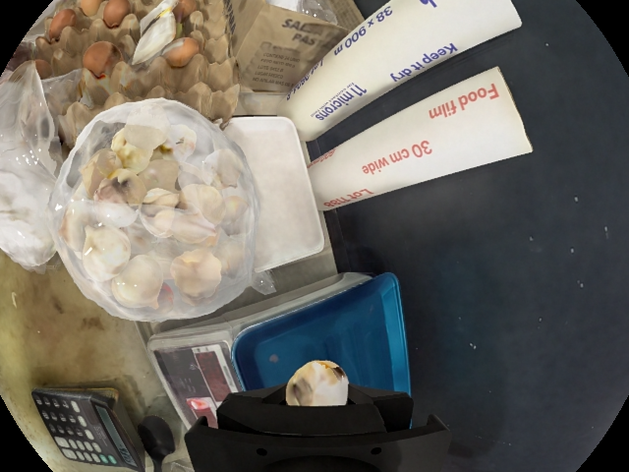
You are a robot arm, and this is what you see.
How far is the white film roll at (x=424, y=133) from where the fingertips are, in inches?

9.3

